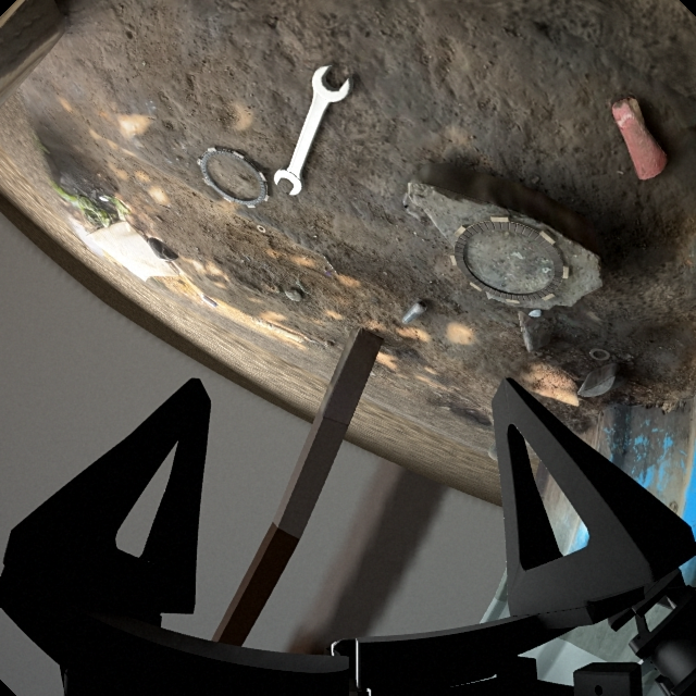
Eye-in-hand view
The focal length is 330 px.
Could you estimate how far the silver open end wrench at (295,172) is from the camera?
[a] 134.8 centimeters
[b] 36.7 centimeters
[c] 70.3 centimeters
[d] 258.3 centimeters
[b] 36.7 centimeters
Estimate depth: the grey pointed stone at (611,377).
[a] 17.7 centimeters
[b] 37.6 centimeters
[b] 37.6 centimeters
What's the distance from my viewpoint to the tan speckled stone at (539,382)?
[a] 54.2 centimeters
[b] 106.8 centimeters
[a] 54.2 centimeters
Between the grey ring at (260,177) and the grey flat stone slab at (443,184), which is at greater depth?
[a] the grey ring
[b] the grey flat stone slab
[a] the grey ring
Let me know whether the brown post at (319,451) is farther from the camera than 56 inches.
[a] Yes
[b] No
[b] No
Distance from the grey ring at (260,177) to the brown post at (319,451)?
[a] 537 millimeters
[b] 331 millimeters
[a] 537 millimeters
